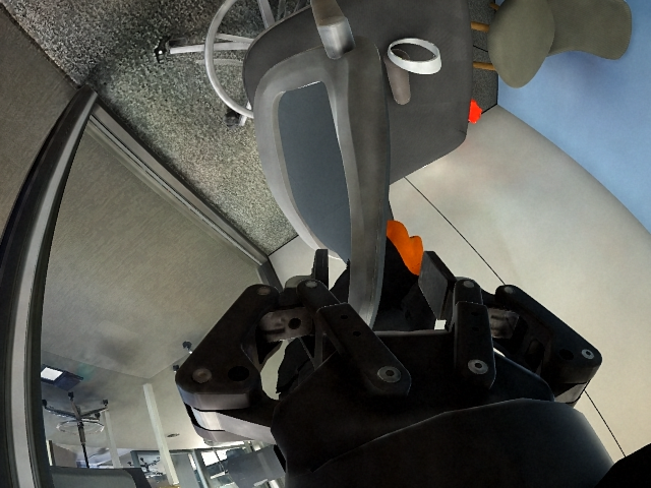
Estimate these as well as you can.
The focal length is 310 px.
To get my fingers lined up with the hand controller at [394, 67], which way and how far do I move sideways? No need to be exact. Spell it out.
ten centimetres right

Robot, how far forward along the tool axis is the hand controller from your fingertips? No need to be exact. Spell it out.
thirty-nine centimetres

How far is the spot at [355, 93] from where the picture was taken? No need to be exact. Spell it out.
nineteen centimetres

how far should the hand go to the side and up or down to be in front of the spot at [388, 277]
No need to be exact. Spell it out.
three centimetres right; seven centimetres down

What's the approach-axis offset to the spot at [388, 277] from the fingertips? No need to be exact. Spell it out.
eleven centimetres

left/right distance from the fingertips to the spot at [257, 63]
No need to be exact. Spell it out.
twelve centimetres left

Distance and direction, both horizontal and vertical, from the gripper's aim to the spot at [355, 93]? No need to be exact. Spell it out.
one centimetre left; ten centimetres up

